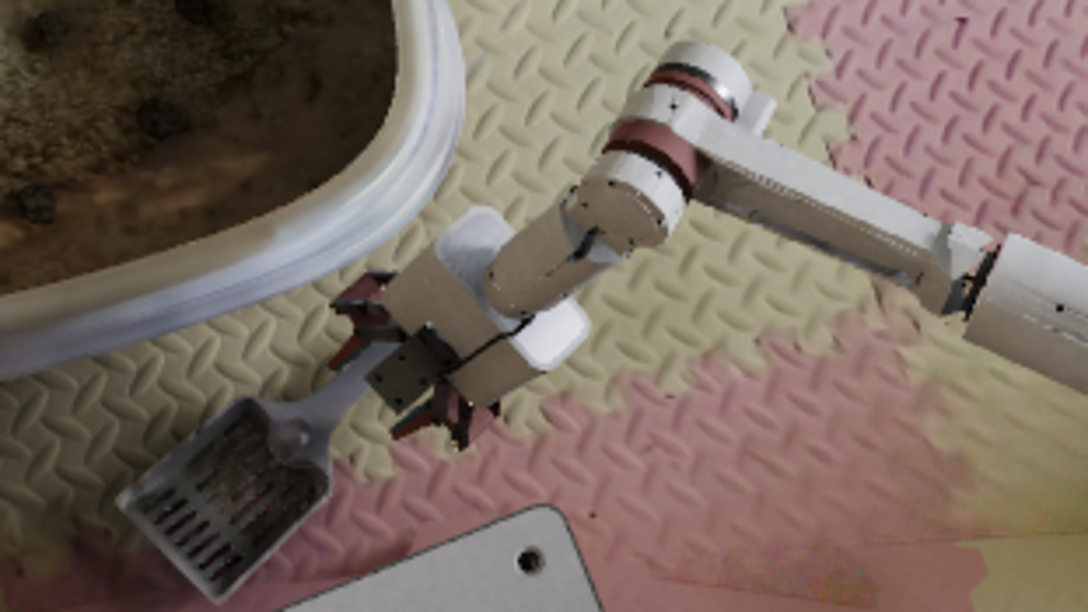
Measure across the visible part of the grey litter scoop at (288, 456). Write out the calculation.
Real size ≈ 8.2 cm
Opposite edges: (231, 399), (328, 496)
Size in pixels = √((328 - 231)² + (496 - 399)²) = 137 px
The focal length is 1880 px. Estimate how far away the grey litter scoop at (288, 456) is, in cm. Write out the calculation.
Distance from the camera = focal length × real size / size in pixels = 1880 × 8.2 / 137 = 112.5 cm
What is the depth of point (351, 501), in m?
1.131
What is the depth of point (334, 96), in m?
1.161
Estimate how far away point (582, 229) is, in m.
0.859
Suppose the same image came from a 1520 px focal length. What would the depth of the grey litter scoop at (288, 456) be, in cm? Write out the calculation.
Distance from the camera = focal length × real size / size in pixels = 1520 × 8.2 / 137 = 91.0 cm
